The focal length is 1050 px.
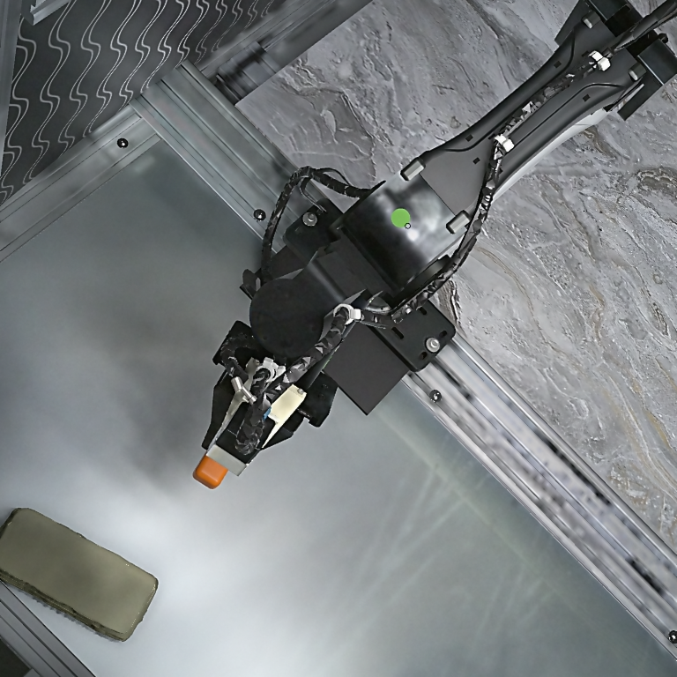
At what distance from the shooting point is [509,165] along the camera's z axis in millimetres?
777

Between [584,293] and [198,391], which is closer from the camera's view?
[198,391]

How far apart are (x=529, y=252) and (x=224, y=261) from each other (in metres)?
0.35

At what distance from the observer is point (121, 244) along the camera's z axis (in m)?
1.02

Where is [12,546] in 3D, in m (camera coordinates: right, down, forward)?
(-0.270, 0.172, 0.871)

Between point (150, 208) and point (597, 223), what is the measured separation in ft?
1.72

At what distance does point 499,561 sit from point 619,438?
209mm

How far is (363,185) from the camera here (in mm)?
1140

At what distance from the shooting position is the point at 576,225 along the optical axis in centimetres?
121.9

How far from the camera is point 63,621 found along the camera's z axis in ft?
2.92

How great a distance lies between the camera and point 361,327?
107.3 centimetres

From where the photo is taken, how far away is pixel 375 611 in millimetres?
985

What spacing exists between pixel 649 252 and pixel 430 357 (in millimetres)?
340

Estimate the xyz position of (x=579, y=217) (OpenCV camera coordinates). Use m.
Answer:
(0.281, -0.141, 1.224)

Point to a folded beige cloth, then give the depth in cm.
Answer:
(80,567), 88.3 cm

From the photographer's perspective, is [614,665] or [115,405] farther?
[614,665]

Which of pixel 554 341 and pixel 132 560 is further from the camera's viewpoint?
pixel 554 341

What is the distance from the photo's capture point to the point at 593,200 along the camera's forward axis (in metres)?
1.24
